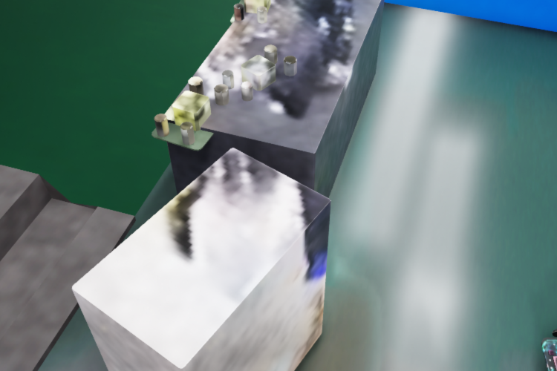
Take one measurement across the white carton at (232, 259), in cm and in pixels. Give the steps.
Real size ≈ 12.7 cm
Opposite edges: (103, 259), (326, 259)
Apparent size = 326 - 103 = 223 px
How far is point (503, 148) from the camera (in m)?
0.59
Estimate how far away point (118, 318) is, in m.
0.28
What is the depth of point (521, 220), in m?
0.53
